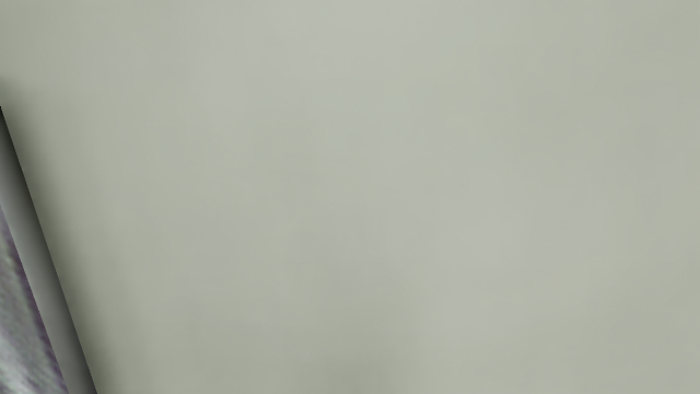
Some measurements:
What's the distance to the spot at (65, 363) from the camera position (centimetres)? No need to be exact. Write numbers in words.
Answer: Thirteen centimetres
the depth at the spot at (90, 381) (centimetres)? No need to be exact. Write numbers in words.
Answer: Fourteen centimetres
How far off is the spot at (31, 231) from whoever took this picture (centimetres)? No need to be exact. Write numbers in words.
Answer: Twelve centimetres
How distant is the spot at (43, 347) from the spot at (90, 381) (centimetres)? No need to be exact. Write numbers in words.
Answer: Two centimetres
